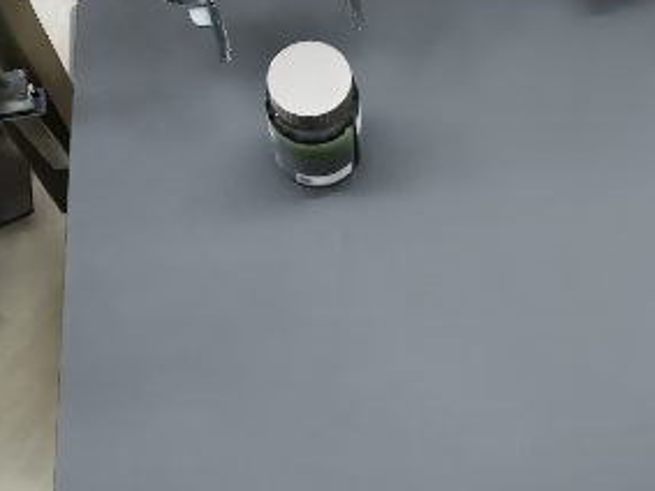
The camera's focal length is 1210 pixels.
> How far is the point at <470, 181> located from the bottle seen at <318, 156>? Roughly is fine.
13 cm
> Checking: how far is the point at <487, 360> from the point at <255, 364>? Roughly is fine.
16 cm
> How far does the bottle seen at <318, 156> lie from the point of view of this shot? Roughly is fine.
82 cm
> 50 cm — is the point at <255, 364> closer than that to the camera? Yes or no?
no
